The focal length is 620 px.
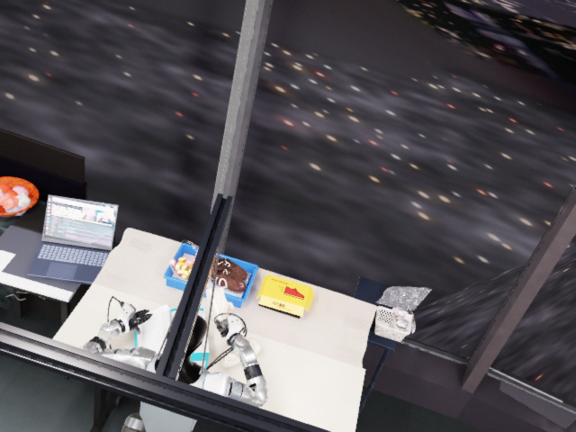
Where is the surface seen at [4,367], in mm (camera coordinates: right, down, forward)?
(-1423, 762, 3139)

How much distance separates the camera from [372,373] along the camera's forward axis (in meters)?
3.443

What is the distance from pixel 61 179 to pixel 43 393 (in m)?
1.073

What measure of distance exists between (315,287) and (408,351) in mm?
895

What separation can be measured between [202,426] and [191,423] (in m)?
1.112

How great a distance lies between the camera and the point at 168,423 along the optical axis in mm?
2082

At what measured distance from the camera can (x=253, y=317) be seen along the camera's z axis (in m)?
2.704

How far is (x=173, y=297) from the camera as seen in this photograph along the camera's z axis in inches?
106.19

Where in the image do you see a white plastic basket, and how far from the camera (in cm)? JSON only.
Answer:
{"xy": [400, 323], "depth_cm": 293.2}

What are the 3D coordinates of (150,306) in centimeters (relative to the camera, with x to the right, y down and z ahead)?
(-57.8, 38.1, 263.0)

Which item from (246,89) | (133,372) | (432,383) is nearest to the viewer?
(133,372)

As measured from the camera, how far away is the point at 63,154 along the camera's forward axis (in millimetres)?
3136

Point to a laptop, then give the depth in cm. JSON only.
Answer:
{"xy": [77, 221], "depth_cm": 300.5}

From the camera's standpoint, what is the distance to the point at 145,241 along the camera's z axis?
2.933 meters

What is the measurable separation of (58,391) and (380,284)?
1703 millimetres

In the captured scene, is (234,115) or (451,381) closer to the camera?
(234,115)

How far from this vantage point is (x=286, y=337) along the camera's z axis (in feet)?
8.701

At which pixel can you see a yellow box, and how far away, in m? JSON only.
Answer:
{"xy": [279, 300], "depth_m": 2.711}

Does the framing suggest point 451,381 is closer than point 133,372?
No

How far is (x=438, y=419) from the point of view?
3.445 m
